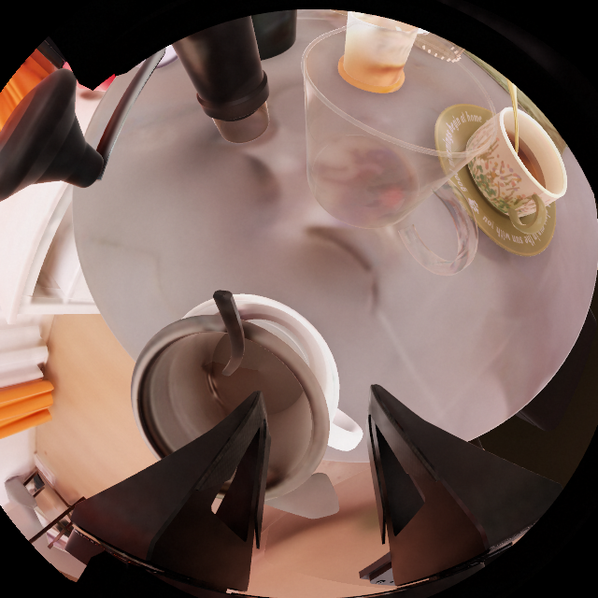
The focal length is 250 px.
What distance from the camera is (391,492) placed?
64 millimetres

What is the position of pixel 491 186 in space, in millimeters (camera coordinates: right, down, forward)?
(162, -95, 153)

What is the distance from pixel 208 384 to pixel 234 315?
0.113 m

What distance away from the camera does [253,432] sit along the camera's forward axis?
2.93 inches

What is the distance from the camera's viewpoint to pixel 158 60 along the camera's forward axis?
5.2 centimetres

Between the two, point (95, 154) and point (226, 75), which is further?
point (226, 75)

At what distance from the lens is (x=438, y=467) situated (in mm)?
38

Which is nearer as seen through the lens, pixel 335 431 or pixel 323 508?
pixel 323 508

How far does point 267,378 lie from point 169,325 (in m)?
0.096

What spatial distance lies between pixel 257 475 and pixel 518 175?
246 mm

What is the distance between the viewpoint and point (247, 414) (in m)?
0.075

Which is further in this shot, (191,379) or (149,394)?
(191,379)

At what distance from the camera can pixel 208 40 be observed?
0.249ft

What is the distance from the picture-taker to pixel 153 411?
0.303 ft

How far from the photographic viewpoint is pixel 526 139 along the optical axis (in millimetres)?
136

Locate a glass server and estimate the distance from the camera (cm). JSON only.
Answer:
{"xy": [385, 94], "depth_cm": 13.0}

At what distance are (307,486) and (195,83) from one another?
23.4 centimetres

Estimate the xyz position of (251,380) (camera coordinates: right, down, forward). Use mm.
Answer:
(-33, 57, 165)
